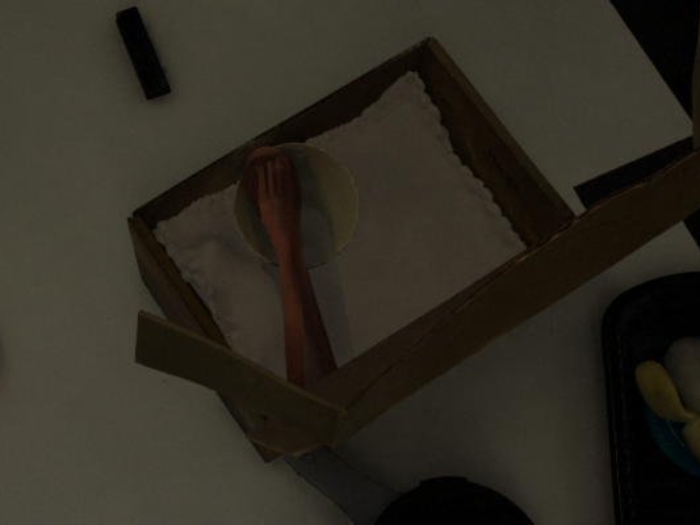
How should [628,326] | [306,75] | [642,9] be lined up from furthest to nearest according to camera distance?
[642,9], [306,75], [628,326]

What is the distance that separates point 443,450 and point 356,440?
0.058 meters

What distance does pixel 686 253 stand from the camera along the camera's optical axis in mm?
1143

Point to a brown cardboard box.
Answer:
(330, 410)

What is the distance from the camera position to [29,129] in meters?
1.160

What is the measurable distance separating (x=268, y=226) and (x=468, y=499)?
0.696 feet

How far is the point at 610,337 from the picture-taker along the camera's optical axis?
1.083 m

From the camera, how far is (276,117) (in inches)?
46.17

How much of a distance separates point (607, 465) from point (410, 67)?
294 mm

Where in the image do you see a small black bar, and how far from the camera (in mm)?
[149, 74], 1163 mm

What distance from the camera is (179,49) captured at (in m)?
1.192

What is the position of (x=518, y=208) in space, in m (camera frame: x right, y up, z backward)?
(0.112, 0.036, -1.082)

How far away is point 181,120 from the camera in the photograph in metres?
1.169

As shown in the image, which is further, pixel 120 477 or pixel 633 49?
pixel 633 49

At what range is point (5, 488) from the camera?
1.054m

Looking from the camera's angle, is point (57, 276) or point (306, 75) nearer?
point (57, 276)

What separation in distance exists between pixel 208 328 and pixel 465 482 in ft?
0.593

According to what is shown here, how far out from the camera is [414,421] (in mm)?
1084

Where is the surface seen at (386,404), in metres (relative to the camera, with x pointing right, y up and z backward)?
(0.018, -0.071, -0.813)
